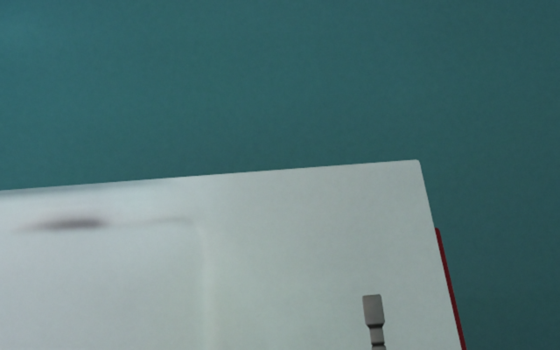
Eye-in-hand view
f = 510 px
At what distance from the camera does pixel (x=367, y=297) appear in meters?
It's about 0.207 m away.
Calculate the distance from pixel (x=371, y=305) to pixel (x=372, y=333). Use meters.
roughly 0.011 m
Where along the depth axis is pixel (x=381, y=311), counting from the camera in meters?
It's about 0.204 m away.
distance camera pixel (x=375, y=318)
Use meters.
Estimated at 0.203 m.
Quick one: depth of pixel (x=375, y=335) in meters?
Maybe 0.200 m.
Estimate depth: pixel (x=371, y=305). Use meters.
I'd estimate 0.206 m.
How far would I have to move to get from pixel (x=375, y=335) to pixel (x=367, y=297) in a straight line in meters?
My estimate is 0.015 m.
